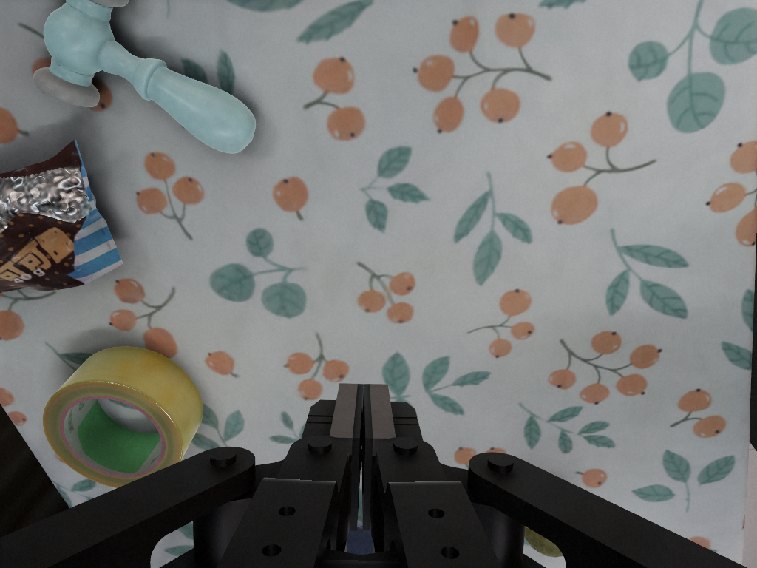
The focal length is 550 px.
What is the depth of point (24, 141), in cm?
36.2
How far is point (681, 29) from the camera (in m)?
0.308
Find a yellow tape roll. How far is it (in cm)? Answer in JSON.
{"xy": [135, 458], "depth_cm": 44.6}
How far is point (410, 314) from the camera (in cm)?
40.3
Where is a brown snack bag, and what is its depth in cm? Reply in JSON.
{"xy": [79, 248], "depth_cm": 35.3}
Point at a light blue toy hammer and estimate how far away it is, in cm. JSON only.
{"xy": [209, 112], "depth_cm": 31.4}
